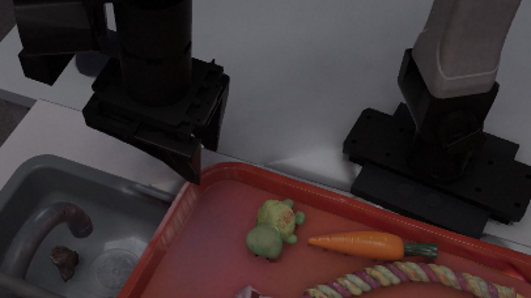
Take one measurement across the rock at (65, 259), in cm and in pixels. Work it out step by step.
Physical size ≈ 3.8 cm
Edge pixels: (57, 245), (74, 273)
Apparent size = sqrt((74 - 57)^2 + (273 - 245)^2) = 33 px
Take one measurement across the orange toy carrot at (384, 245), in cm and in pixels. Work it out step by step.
Physical size ≈ 11.7 cm
Edge pixels: (316, 245), (436, 245)
Apparent size = 436 - 316 = 120 px
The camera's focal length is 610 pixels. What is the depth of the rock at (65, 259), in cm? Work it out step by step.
Depth = focal length * physical size / apparent size = 610 * 3.8 / 33 = 70.2 cm
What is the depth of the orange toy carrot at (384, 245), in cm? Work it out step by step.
Depth = focal length * physical size / apparent size = 610 * 11.7 / 120 = 59.5 cm
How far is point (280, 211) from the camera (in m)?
0.620
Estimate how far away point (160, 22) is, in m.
0.417
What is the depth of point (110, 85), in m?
0.503
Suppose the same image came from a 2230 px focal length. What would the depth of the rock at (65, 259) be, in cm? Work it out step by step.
Depth = focal length * physical size / apparent size = 2230 * 3.8 / 33 = 256.8 cm
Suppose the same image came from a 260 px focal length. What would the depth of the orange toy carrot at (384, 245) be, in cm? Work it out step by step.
Depth = focal length * physical size / apparent size = 260 * 11.7 / 120 = 25.4 cm
